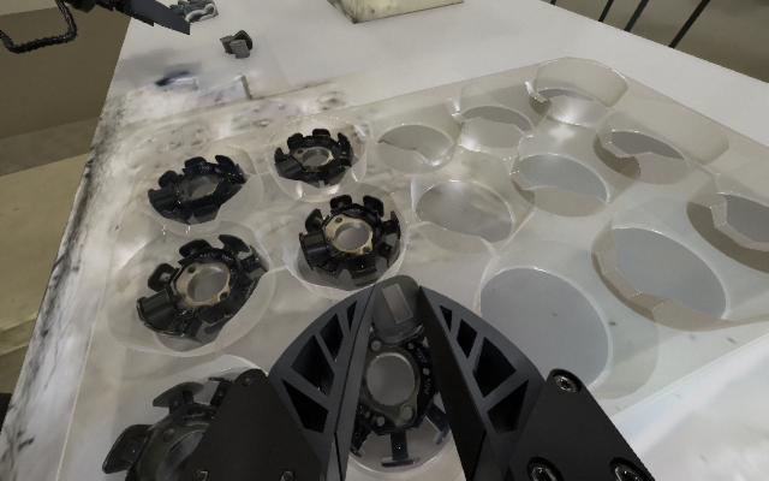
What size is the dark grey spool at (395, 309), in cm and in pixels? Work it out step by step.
Physical size ≈ 3.3 cm
Endpoints: (391, 278), (400, 343)
Apparent size = √((400 - 391)² + (343 - 278)²) = 66 px
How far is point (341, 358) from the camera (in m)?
0.08
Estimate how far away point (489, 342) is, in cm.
8.4
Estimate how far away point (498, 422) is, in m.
0.07
